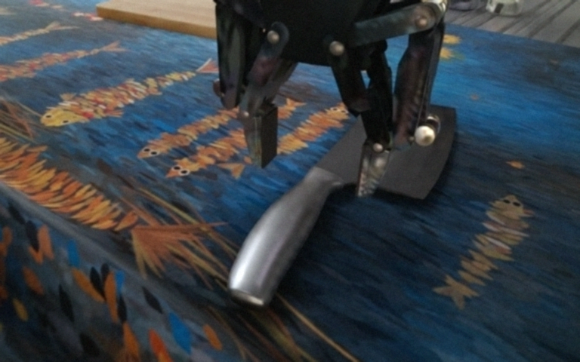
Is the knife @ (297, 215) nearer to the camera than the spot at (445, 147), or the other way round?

the knife @ (297, 215)

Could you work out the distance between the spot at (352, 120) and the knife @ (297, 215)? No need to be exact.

about 7in

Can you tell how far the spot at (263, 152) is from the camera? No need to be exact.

about 11in

